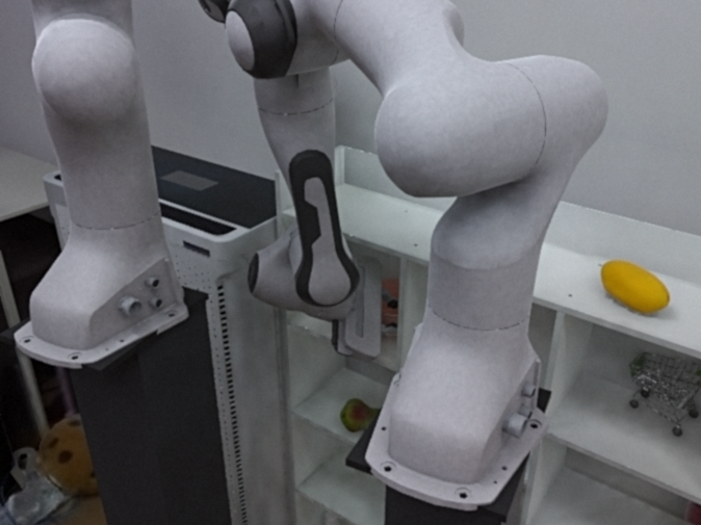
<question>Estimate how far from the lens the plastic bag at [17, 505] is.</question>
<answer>183.6 cm.</answer>
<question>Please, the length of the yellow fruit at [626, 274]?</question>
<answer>10.9 cm.</answer>
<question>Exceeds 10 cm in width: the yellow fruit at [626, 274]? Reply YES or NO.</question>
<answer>NO.</answer>
